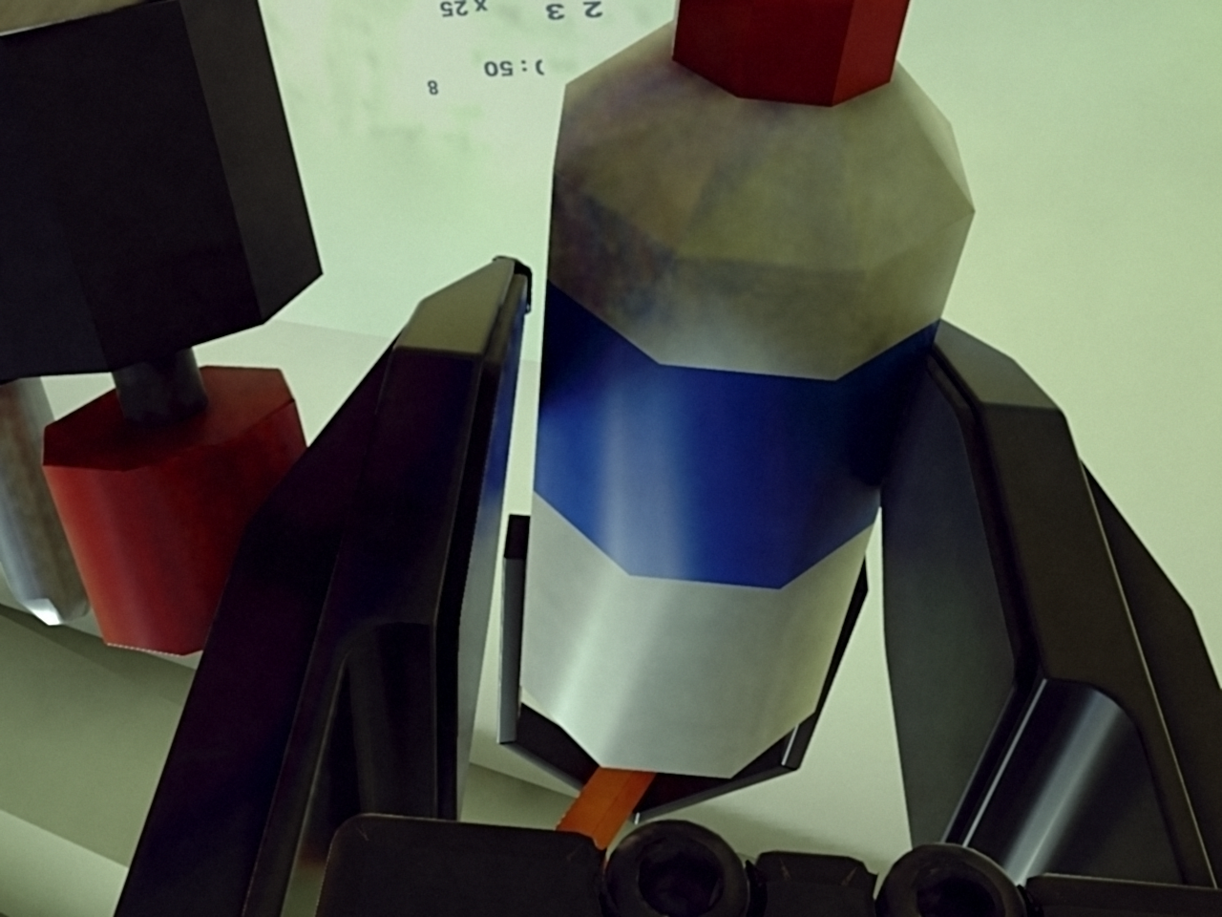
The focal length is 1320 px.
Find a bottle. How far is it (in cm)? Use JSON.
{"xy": [680, 478], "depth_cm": 10.7}
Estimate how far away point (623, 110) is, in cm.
9.7
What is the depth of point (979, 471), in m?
0.09
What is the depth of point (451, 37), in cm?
184.4
